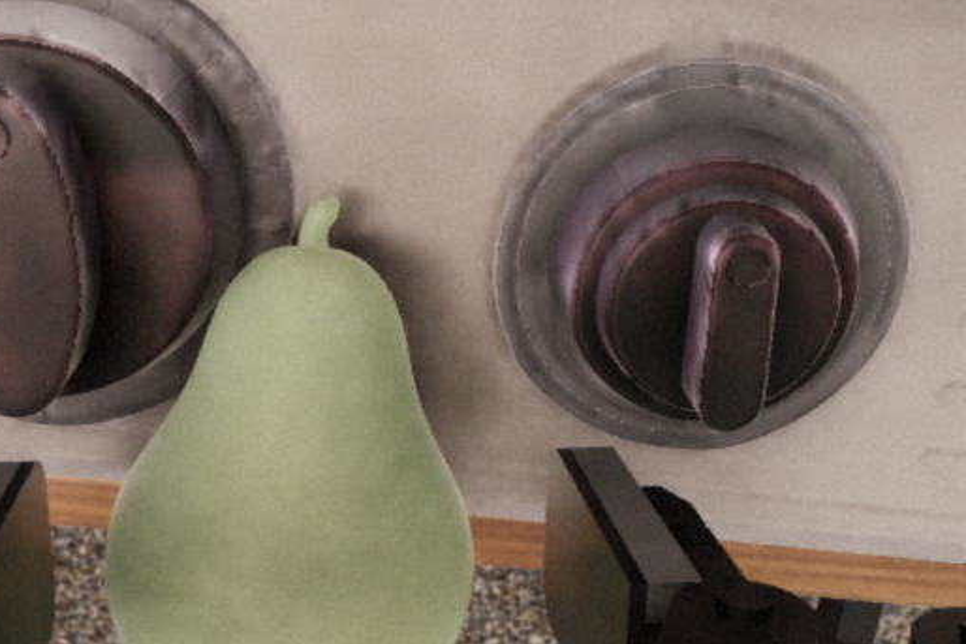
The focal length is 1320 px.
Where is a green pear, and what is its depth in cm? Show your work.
Location: (252, 598)
Endpoints: (105, 546), (432, 434)
Size in the image = sqrt((432 - 105)^2 + (546 - 434)^2) = 346 px
True size ≈ 3.8 cm
Distance from the camera = focal length * true size / size in the image = 1320 * 3.8 / 346 = 14.5 cm
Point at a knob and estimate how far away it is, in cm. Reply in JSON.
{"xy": [720, 265], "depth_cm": 13.7}
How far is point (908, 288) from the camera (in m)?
0.161
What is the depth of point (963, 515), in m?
0.173
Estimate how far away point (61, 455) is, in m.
0.172
